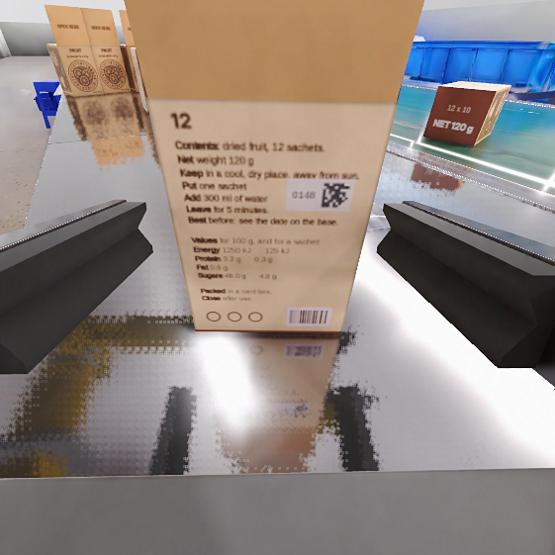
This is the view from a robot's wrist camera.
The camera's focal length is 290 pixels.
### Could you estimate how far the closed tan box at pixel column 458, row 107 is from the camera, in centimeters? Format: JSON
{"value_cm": 41.0}

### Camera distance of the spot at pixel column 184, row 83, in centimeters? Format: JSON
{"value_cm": 7.8}

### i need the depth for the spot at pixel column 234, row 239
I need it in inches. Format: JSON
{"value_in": 4.4}

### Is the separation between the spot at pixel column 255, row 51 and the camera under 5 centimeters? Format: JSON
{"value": false}

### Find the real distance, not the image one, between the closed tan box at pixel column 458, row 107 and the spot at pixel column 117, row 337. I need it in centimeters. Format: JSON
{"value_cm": 50.8}

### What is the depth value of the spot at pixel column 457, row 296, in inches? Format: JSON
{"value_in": 2.9}

